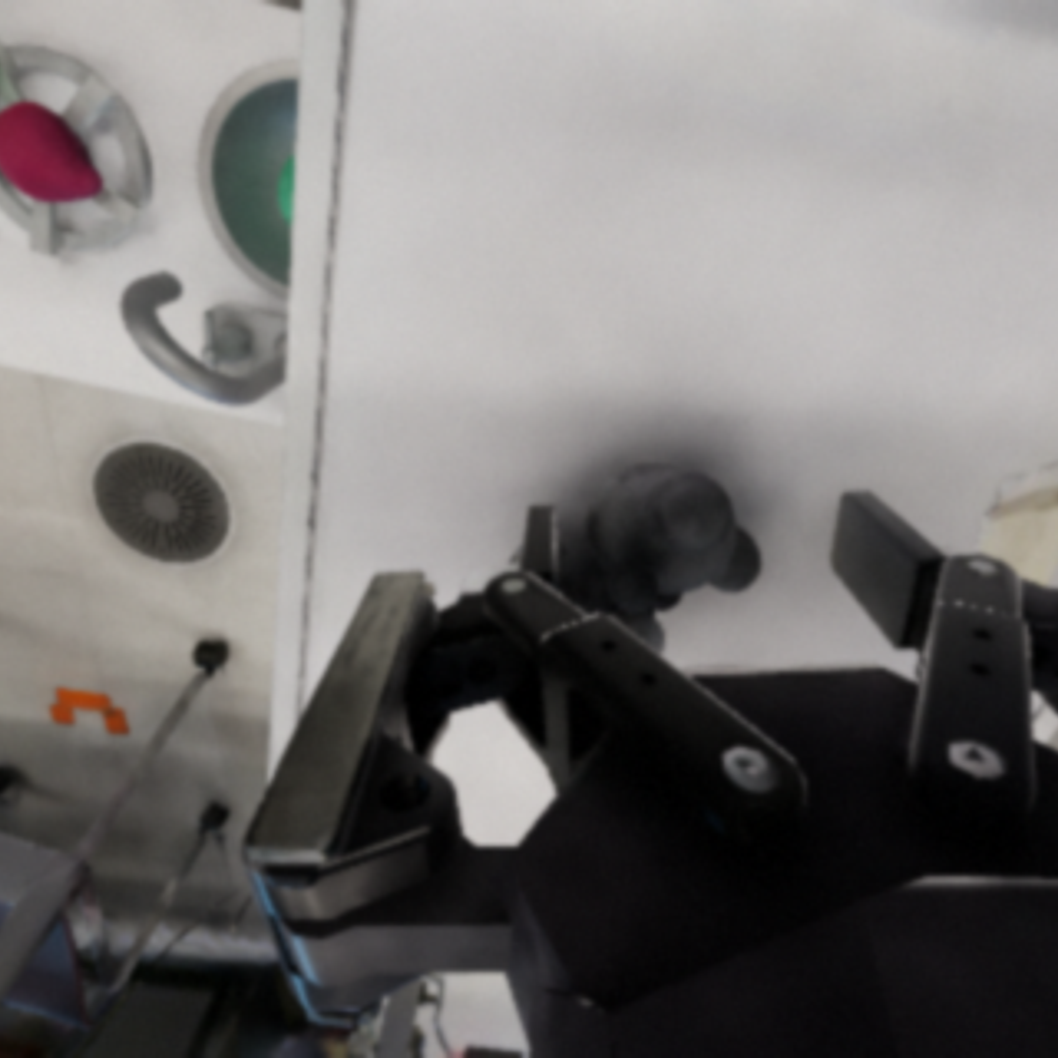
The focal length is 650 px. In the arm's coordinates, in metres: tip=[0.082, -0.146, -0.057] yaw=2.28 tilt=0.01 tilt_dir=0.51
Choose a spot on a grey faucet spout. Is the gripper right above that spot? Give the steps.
Grey faucet spout: pixel (140, 325)
Spot straight below the gripper: (677, 496)
Gap right in the image ≈ -0.279 m
Gap up in the image ≈ 0.025 m
Image right, in the arm's axes = (cos(yaw), sin(yaw)) = (cos(2.28), sin(2.28)) = (-0.651, 0.759)
Image up, in the arm's axes = (-sin(yaw), cos(yaw)) = (-0.759, -0.651)
Move = gap right × image right + gap up × image up = -0.279 × (-0.651, 0.759) + 0.025 × (-0.759, -0.651) = (0.163, -0.228) m
Goal = tip + move = (0.082, -0.146) + (0.163, -0.228) = (0.245, -0.374) m
Length of the move = √(0.163² + (-0.228)²) = 0.280 m
Lined up (within 0.02 m)? 0.280 ≥ 0.02, so no
